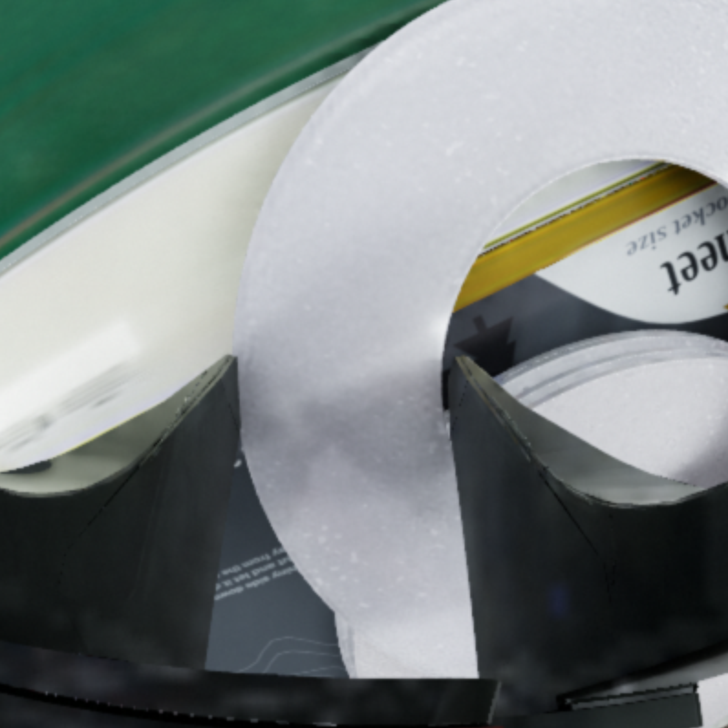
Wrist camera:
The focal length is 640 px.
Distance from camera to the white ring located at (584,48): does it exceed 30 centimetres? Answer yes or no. No.
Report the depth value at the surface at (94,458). Maybe 8.4 centimetres.
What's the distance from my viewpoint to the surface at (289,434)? Approximately 14.9 centimetres.
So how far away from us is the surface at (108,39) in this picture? Roughly 15.4 centimetres from the viewpoint.
